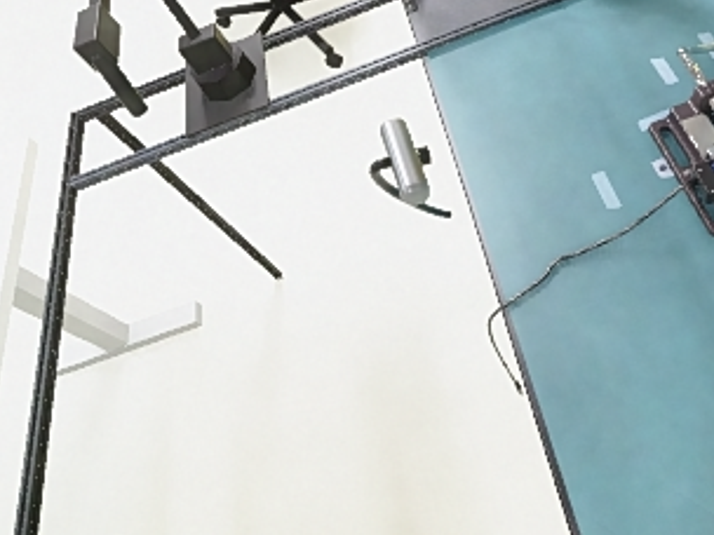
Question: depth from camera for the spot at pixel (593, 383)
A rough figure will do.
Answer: 28 inches.

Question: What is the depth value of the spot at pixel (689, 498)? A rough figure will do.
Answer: 24 inches.

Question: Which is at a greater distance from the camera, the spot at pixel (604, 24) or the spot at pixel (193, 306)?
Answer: The spot at pixel (193, 306).

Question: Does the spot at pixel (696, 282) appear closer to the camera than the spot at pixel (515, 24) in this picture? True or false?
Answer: True.

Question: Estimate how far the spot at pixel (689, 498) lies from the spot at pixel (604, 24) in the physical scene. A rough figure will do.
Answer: 28 inches.

